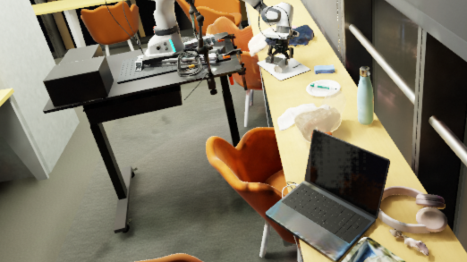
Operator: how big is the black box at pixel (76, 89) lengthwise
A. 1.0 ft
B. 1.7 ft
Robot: A
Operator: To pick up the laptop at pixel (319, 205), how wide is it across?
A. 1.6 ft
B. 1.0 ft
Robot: B
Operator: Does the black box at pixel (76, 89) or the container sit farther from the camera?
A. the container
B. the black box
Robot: B
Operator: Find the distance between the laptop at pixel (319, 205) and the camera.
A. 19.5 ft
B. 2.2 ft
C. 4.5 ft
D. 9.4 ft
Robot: C
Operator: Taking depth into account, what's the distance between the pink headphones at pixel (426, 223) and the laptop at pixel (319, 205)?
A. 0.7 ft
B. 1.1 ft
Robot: B
